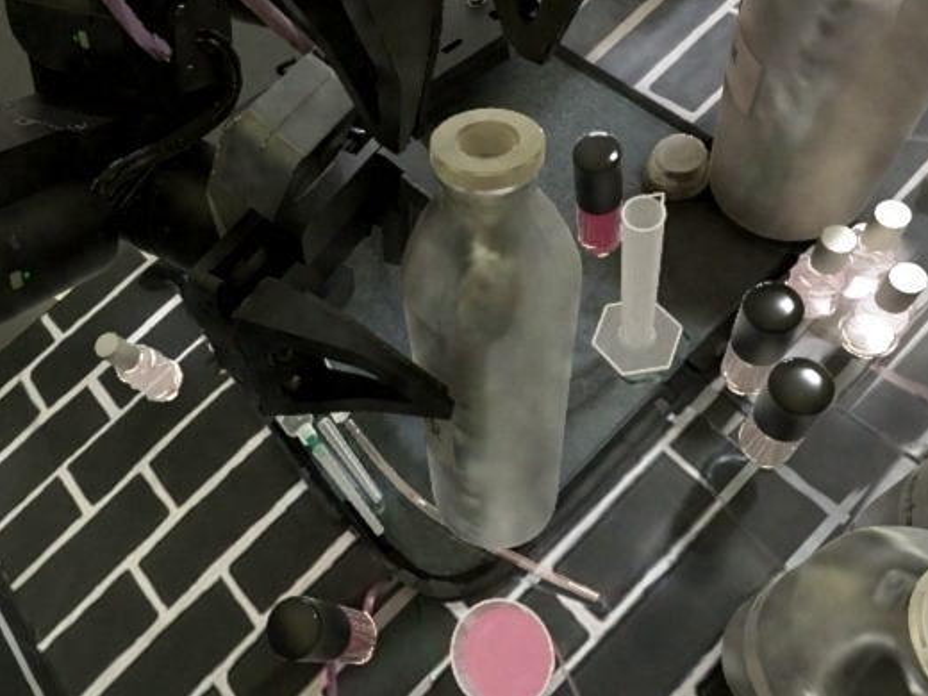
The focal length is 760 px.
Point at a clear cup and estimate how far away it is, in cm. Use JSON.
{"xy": [495, 662], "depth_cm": 35.0}
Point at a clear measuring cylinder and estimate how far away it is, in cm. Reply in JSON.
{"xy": [625, 339], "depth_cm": 41.1}
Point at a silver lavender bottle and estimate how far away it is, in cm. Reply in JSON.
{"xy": [504, 248], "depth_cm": 23.3}
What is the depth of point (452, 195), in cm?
22.9
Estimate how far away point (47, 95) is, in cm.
31.8
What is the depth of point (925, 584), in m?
0.162
